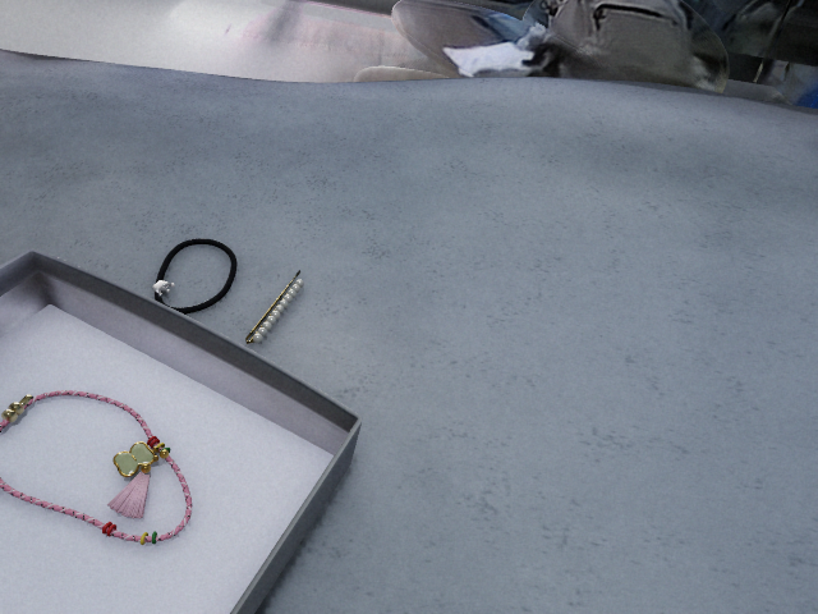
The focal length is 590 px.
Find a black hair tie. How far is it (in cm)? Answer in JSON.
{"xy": [226, 287], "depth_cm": 36.1}
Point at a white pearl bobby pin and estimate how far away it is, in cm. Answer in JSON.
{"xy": [286, 301], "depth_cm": 35.9}
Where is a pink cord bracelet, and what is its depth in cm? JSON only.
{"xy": [133, 491], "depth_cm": 25.8}
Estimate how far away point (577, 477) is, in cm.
30.8
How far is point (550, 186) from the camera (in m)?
0.475
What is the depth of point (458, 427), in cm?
31.8
